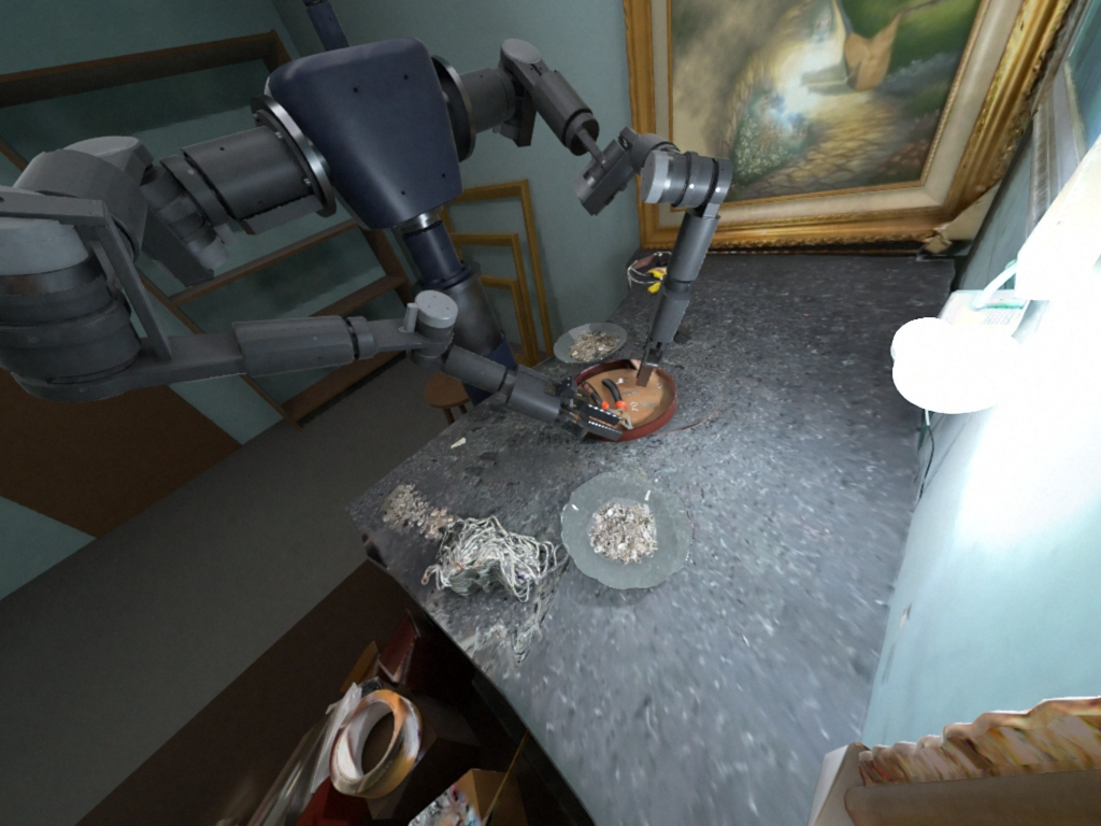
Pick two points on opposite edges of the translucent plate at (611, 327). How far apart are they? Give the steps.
Physical size ≈ 18.3 cm
Edge pixels: (556, 343), (625, 343)
Size in pixels = 625 − 556 = 69 px
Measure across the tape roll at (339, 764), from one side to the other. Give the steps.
Physical size ≈ 10.7 cm
Edge pixels: (338, 727), (412, 764)
Size in pixels = √((412 − 338)² + (764 − 727)²) = 83 px
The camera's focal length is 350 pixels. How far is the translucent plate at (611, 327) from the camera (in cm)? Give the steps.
Depth = focal length × physical size / size in pixels = 350 × 18.3 / 69 = 92.8 cm
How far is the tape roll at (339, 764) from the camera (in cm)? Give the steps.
Depth = focal length × physical size / size in pixels = 350 × 10.7 / 83 = 45.1 cm
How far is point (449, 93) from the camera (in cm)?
69.9
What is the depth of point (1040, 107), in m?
0.54
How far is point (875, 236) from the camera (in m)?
0.85
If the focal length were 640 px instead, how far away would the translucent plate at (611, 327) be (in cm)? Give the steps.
Depth = focal length × physical size / size in pixels = 640 × 18.3 / 69 = 169.7 cm
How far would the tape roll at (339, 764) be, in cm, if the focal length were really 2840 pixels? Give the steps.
Depth = focal length × physical size / size in pixels = 2840 × 10.7 / 83 = 366.1 cm
